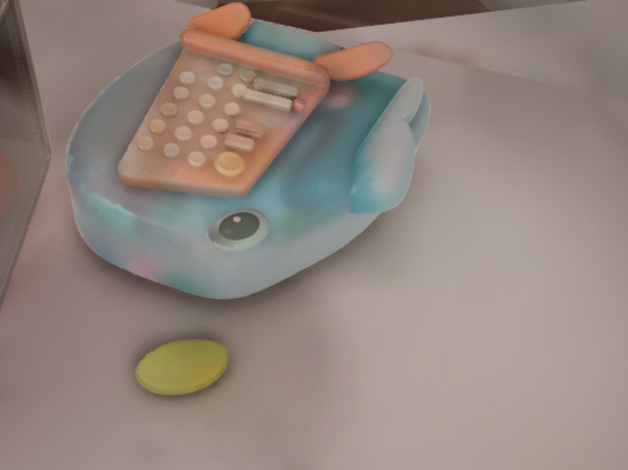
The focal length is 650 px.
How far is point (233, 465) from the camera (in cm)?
32.9
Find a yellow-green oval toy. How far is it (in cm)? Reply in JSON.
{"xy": [177, 371], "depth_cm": 34.1}
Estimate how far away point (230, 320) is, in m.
0.374
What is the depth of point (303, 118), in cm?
37.3
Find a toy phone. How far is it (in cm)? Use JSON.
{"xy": [187, 152], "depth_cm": 33.9}
